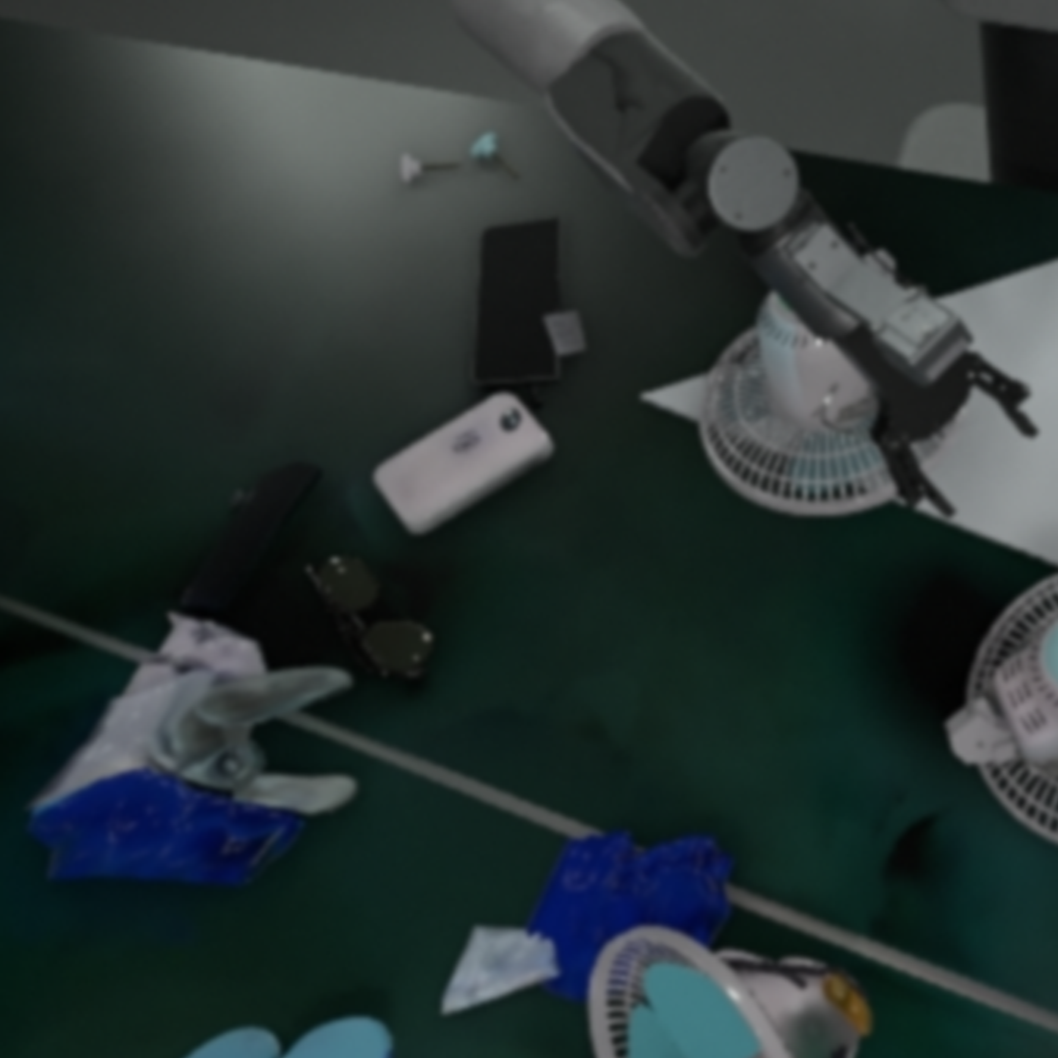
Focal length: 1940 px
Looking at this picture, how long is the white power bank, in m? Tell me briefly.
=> I'd put the white power bank at 0.13 m.
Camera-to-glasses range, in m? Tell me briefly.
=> Close to 1.52 m.
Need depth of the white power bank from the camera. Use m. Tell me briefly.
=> About 1.58 m from the camera.
